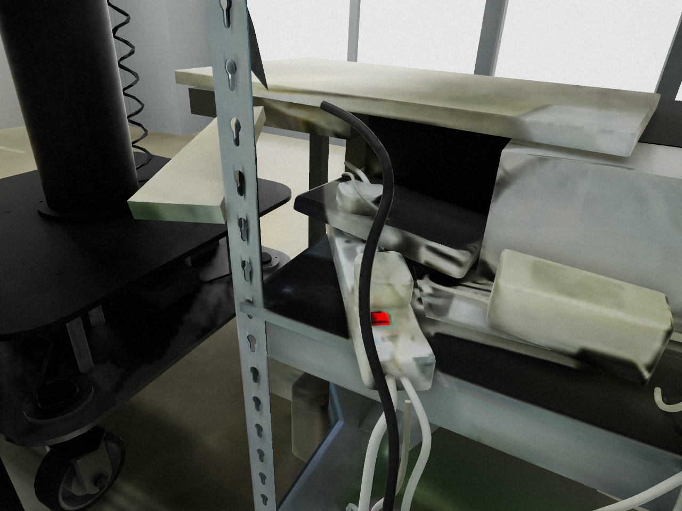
Input: In three-dimensional space, how far apart are the point at (505, 169) and the grey metal rack near (306, 304) in centimeters?
Output: 20.7
Input: In three-dimensional space, how far apart are the off-white box near (567, 298) and the point at (342, 214) in centimeters?
Output: 21.2
Input: In three-dimensional space, how far apart are the cream board near (525, 109) and the point at (508, 89) in centimeters?
Output: 16.4
Input: In three-dimensional space, how far apart are the point at (276, 177) and the point at (575, 261) in centimeters?
Output: 202.9
Input: In three-dimensional space, how far apart are the point at (386, 378) and the point at (573, 443) in centimeters?
Output: 13.5
